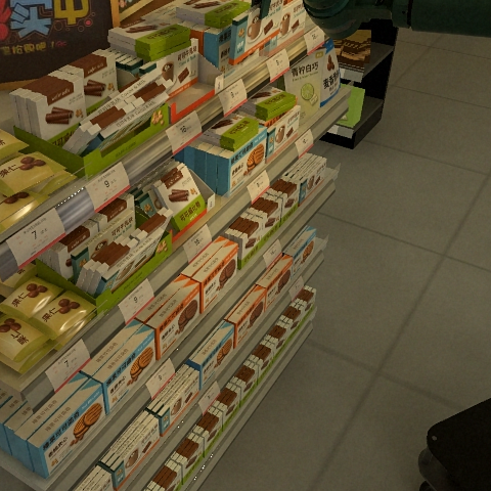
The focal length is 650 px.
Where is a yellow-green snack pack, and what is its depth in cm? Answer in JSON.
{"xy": [62, 319], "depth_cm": 102.0}
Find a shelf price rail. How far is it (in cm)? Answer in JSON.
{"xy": [3, 257], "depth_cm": 82.0}
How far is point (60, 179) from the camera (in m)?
0.91
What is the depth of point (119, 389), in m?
1.27
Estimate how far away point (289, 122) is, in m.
1.52
